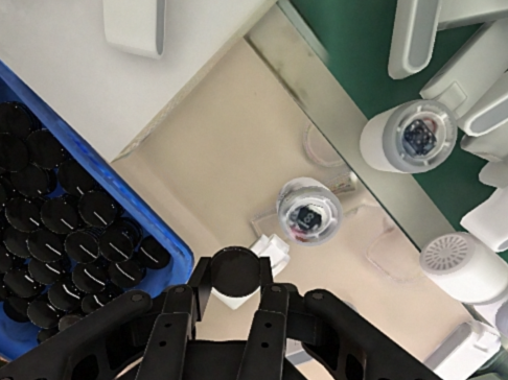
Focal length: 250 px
the black cover @ (9, 121) separation from fingertips:
256 mm
